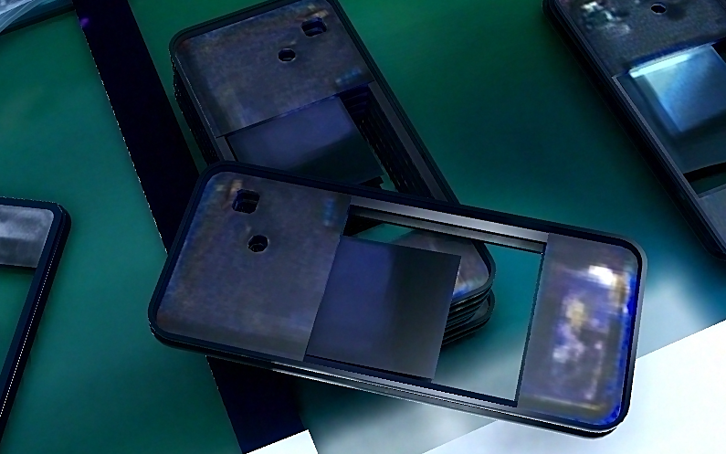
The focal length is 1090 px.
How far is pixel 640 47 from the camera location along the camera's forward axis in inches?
19.38

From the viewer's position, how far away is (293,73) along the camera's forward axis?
443mm

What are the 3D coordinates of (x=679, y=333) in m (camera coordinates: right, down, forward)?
(0.126, 0.042, 0.434)

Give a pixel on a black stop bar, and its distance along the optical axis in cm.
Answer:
[139, 126], 48.3 cm

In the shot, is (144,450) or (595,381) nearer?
(595,381)

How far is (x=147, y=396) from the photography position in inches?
16.66

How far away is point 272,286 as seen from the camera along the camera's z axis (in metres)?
0.375

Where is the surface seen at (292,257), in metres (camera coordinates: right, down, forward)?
(-0.025, 0.011, 0.381)

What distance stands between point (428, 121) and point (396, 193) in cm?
11.0

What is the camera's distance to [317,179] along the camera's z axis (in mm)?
394

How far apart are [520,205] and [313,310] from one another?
0.134 metres

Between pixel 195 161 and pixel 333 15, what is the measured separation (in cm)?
8.9

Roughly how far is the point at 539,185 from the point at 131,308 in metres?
0.180

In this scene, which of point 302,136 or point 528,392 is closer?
point 528,392

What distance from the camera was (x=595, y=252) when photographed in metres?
0.380

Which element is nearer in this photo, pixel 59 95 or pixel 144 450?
pixel 144 450

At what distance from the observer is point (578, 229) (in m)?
0.381

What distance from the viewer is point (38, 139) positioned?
0.491 metres
